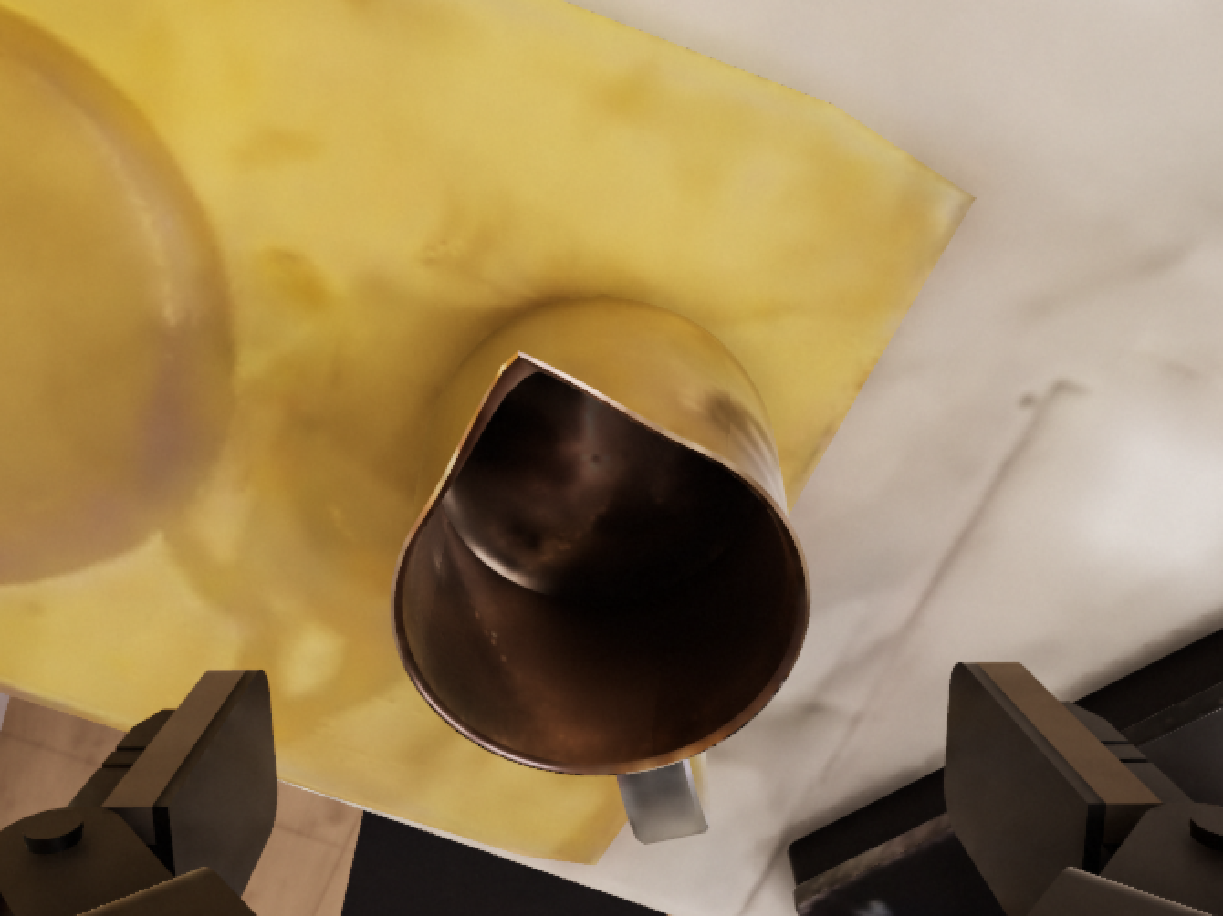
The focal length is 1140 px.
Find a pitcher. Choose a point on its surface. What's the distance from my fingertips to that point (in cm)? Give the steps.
Where the fingertips would meet: at (602, 716), depth ≈ 15.0 cm
Pitcher: at (557, 469), depth ≈ 25.7 cm
Forward = object depth - fingertip depth = 25.7 - 15.0 = 10.7 cm
Right of the fingertips ≈ 0.0 cm
Down from the fingertips ≈ -3.3 cm
Distance = sqrt(forward^2 + right^2 + down^2) = sqrt(10.7^2 + 0.0^2 + (-3.3)^2) = 11.2 cm
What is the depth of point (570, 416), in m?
0.251
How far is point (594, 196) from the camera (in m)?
0.234
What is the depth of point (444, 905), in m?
0.492
